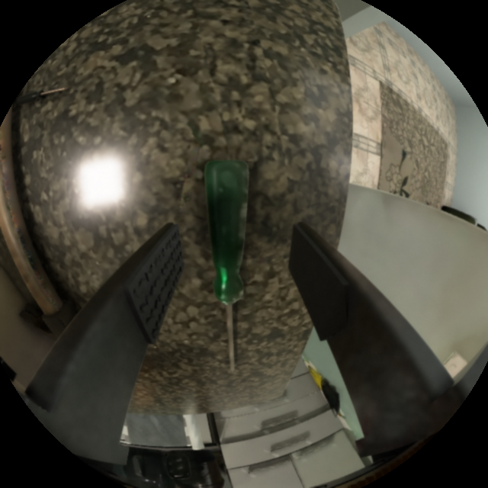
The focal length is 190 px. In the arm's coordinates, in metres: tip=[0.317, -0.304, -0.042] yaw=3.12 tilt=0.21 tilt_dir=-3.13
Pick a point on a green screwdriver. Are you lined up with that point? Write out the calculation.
Green screwdriver: at (231, 230)
Spot straight below the gripper: (226, 228)
Gap right in the image ≈ 0.003 m
Gap up in the image ≈ -0.002 m
Image right, in the arm's axes = (cos(yaw), sin(yaw)) = (cos(3.12), sin(3.12)) = (-1.000, 0.022)
Image up, in the arm's axes = (-sin(yaw), cos(yaw)) = (-0.022, -1.000)
Move = gap right * image right + gap up * image up = 0.003 * (-1.000, 0.022) + (-0.002) * (-0.022, -1.000) = (-0.003, 0.002) m
New position = tip + move = (0.317, -0.304) + (-0.003, 0.002) = (0.314, -0.302) m
Distance to move = sqrt((-0.003)^2 + 0.002^2) = 0.004 m
Lined up (within 0.02 m)? 0.004 < 0.02, so yes
